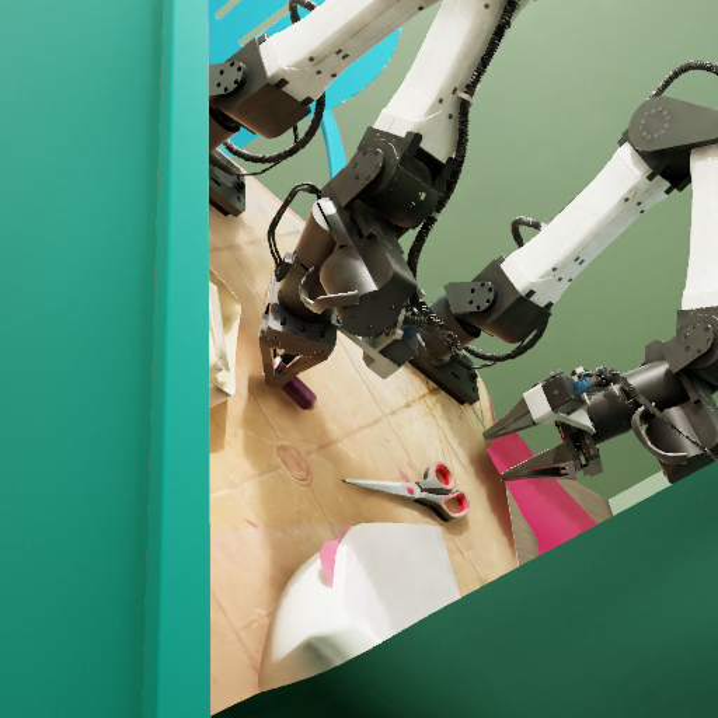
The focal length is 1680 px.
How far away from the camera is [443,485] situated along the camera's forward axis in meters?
1.79

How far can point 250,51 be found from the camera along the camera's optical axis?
1621 millimetres

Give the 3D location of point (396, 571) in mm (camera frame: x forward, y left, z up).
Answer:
(1524, -34, -193)

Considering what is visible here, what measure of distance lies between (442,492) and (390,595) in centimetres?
32.4

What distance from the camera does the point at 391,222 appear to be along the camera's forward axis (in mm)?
1521

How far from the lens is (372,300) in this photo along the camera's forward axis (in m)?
1.44

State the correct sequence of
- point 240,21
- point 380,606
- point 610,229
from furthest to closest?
point 240,21
point 610,229
point 380,606

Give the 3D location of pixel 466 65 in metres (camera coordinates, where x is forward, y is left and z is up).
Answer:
(1.465, -0.094, 0.256)

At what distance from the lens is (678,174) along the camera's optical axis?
1.81 meters

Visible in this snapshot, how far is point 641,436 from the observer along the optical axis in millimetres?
1667

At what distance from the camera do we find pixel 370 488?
5.497 ft

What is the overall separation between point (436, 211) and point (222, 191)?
0.29 metres

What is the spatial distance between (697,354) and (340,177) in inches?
16.67

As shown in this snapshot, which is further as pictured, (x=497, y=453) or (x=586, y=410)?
(x=497, y=453)

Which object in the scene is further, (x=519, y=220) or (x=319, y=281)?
(x=519, y=220)

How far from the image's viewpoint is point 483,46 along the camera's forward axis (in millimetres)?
1471

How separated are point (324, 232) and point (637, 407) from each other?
41.8cm
